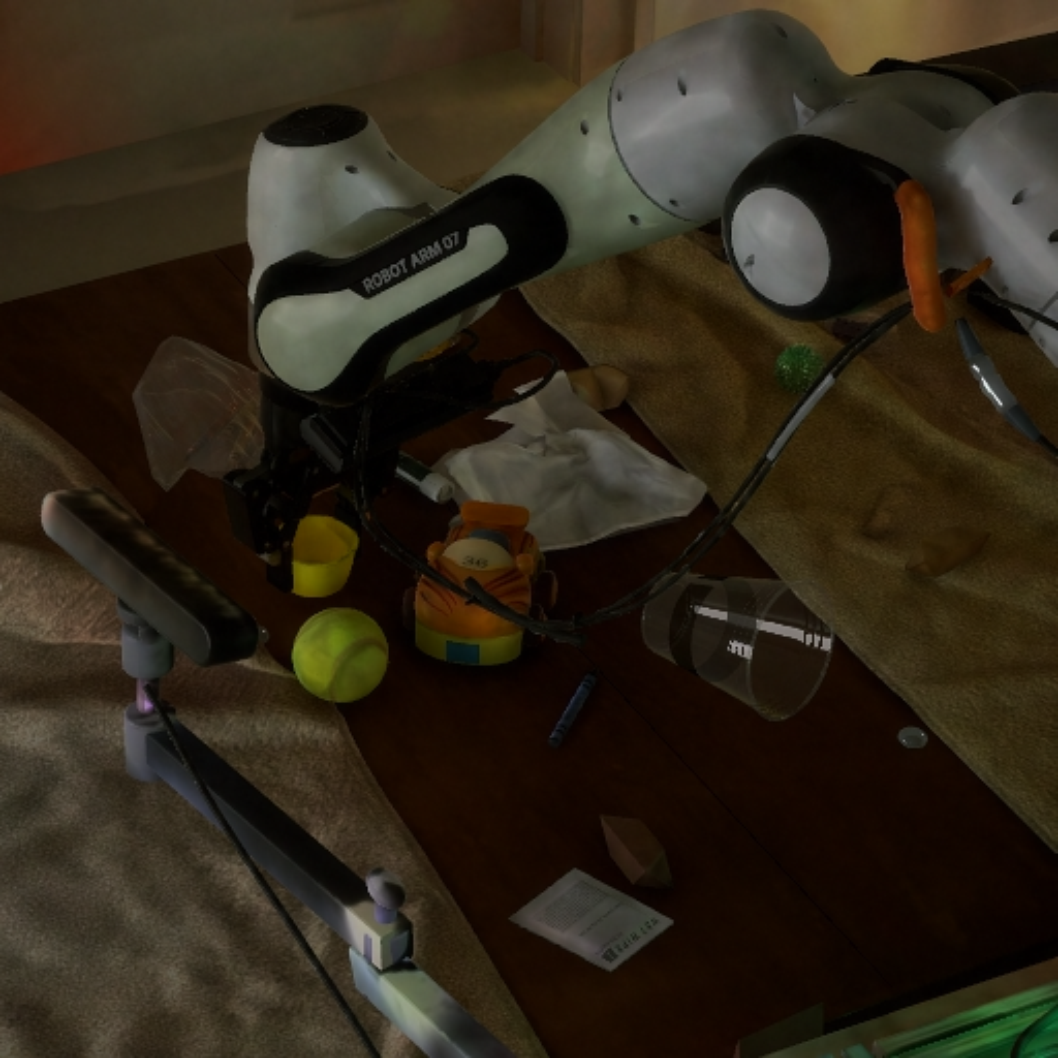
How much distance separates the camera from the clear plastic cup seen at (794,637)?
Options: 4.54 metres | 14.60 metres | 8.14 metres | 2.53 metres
2.53 metres
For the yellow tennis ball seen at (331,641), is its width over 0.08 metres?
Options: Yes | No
No
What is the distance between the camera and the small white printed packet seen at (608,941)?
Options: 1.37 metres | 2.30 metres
2.30 metres
